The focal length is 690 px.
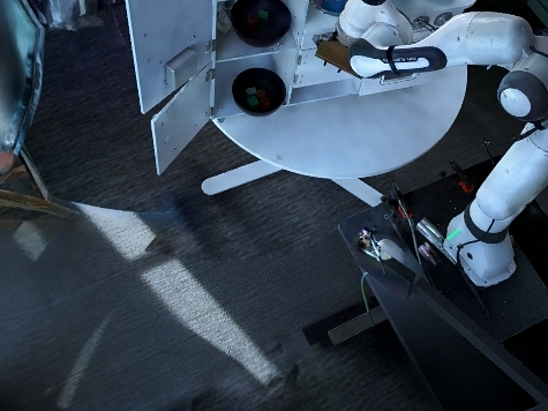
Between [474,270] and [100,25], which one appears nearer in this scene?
[474,270]

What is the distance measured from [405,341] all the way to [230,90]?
96.5 centimetres

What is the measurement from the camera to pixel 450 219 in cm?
199.3

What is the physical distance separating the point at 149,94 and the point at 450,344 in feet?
3.38

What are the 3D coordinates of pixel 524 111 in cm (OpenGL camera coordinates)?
(49.8, 18.7, -135.4)

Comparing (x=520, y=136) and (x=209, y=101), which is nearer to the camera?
(x=520, y=136)

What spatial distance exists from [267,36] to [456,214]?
751mm

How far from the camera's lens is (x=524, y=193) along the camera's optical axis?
61.51 inches

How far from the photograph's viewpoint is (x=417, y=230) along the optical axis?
196.7 cm

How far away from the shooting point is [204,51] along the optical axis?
184.4 centimetres

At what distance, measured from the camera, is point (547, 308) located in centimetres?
189.8

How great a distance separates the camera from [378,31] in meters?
1.59

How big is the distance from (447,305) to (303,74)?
912 mm

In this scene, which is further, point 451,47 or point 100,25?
point 100,25

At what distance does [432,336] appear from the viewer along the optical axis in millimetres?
1841

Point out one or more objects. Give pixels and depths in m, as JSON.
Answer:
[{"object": "black bowl", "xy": [270, 84], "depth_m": 2.223}]

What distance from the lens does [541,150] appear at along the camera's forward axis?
4.795 ft

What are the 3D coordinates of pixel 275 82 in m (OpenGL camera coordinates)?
(0.004, 0.393, -2.210)
